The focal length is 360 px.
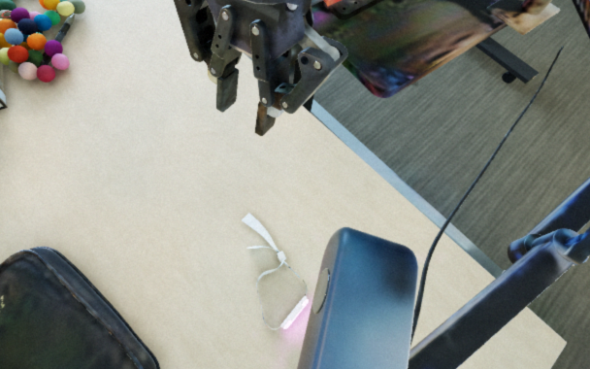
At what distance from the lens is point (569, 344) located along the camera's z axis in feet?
3.995

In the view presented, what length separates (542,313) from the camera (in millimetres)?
1246

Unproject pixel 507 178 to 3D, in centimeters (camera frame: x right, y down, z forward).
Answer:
(77.5, -3.4, 142.6)

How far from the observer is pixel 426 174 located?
140.0cm

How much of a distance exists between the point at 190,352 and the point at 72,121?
373 millimetres

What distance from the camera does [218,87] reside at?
297 mm

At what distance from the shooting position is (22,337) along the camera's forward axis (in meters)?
0.376

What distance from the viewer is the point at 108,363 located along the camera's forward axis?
0.374 metres

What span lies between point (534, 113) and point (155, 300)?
1656mm

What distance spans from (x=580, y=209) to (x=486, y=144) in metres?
1.254

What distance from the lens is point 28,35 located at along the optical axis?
0.558 m

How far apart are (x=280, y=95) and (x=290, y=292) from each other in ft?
0.907

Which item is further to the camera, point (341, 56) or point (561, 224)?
point (561, 224)

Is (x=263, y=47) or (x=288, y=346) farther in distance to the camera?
(x=288, y=346)

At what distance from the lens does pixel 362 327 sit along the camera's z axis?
0.139 m

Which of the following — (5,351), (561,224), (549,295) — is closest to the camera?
(561,224)

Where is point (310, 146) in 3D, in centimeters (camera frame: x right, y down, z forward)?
(2.0, -6.0, 54.5)

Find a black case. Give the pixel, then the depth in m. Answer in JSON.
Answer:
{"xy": [69, 362], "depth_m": 0.372}
